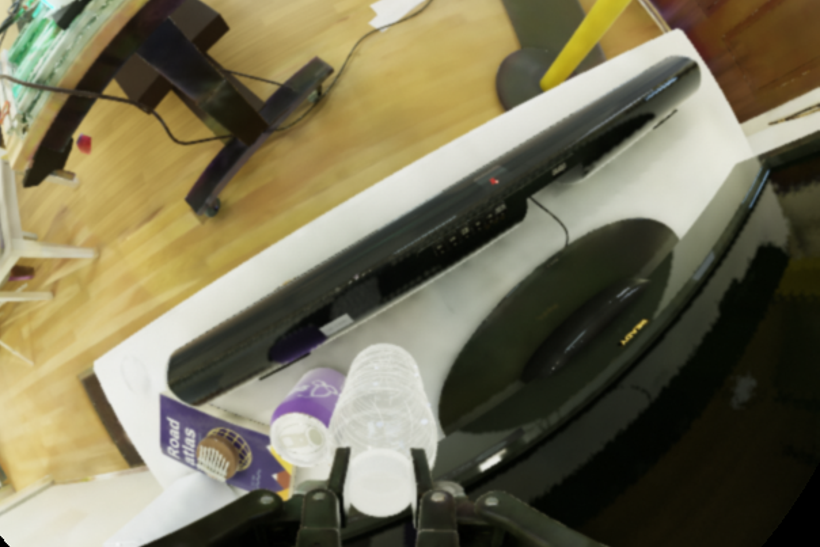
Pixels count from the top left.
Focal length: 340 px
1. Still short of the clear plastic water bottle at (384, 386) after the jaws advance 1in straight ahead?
Yep
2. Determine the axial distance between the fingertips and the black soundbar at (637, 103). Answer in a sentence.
The forward offset of the black soundbar at (637, 103) from the gripper's fingertips along the tool axis is 0.137m.
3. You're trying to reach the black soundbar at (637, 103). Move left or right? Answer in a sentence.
The lateral correction needed for the black soundbar at (637, 103) is to the right.
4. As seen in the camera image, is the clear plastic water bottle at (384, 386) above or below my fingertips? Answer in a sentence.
The clear plastic water bottle at (384, 386) appears above the fingertips in the camera image.
